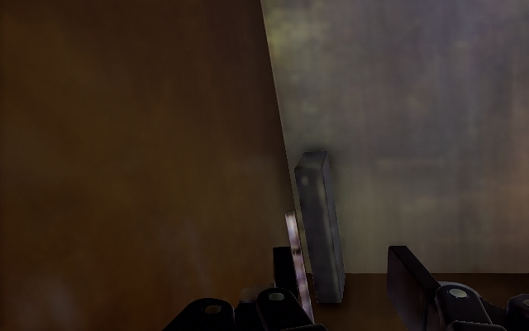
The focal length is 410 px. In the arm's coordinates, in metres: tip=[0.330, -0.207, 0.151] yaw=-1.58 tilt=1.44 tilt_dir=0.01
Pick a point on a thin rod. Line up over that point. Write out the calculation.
Thin rod: pixel (297, 254)
Spot straight below the gripper: below the image
Offset right in the image ≈ -0.015 m
Offset up in the image ≈ 0.053 m
Image right, in the arm's axes = (cos(yaw), sin(yaw)) = (cos(-1.58), sin(-1.58)) = (-0.009, -1.000)
Image up, in the arm's axes = (-sin(yaw), cos(yaw)) = (1.000, -0.009)
Move = offset right × image right + offset up × image up = -0.015 × (-0.009, -1.000) + 0.053 × (1.000, -0.009) = (0.053, 0.015) m
Target = tip + move = (0.330, -0.207) + (0.053, 0.015) = (0.383, -0.192) m
Distance to move = √(0.053² + 0.015²) = 0.055 m
Lined up to begin with (within 0.02 m)? 0.055 ≥ 0.02, so no
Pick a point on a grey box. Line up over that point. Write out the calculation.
Grey box: pixel (329, 240)
Spot straight below the gripper: below the image
Offset right in the image ≈ 0.011 m
Offset up in the image ≈ 0.146 m
Image right, in the arm's axes = (cos(yaw), sin(yaw)) = (cos(-1.58), sin(-1.58)) = (-0.009, -1.000)
Image up, in the arm's axes = (-sin(yaw), cos(yaw)) = (1.000, -0.009)
Move = offset right × image right + offset up × image up = 0.011 × (-0.009, -1.000) + 0.146 × (1.000, -0.009) = (0.146, -0.012) m
Target = tip + move = (0.330, -0.207) + (0.146, -0.012) = (0.476, -0.219) m
Distance to move = √(0.146² + (-0.012)²) = 0.146 m
Lined up to begin with (within 0.02 m)? 0.146 ≥ 0.02, so no
